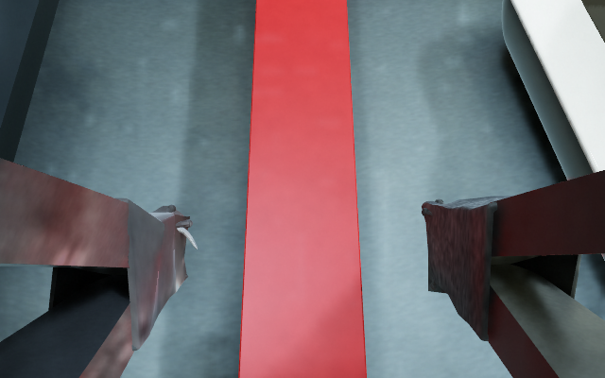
Input: Along the viewing direction, how far away is point 517,359 (millimetres)?
Output: Approximately 83 millimetres
Input: Point 151,13 farther than point 294,93 by (millimetres)?
Output: Approximately 58 millimetres
Input: Give the depth of the red bracket at 320,335 relative to the camera. Measure in millimetres.
Output: Approximately 115 millimetres
Input: For this image, determine the depth of point 233,273. Measure in millimetres.
Output: Approximately 157 millimetres
Input: Tell me the distance between point 294,93 and the red bracket at 320,335. Measure in millimetres.
Output: Approximately 62 millimetres
